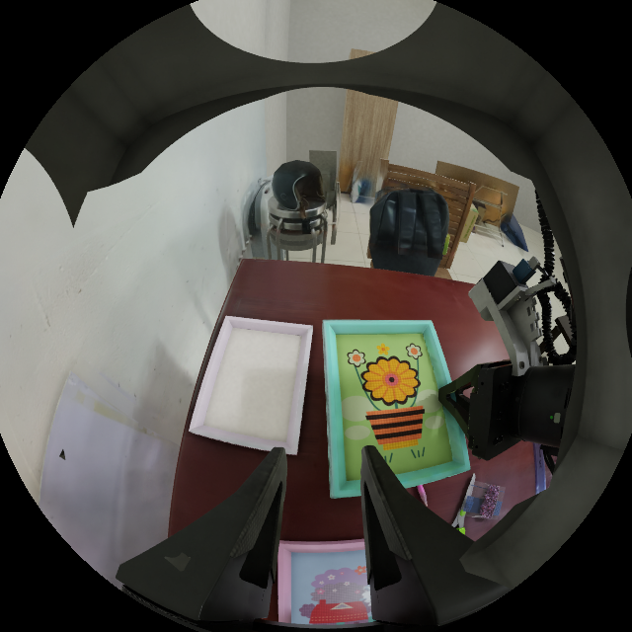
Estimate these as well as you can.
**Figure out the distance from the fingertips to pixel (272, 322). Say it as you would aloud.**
twenty-seven centimetres

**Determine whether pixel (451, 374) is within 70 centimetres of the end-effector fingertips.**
yes

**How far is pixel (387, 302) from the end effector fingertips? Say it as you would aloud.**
thirty-four centimetres

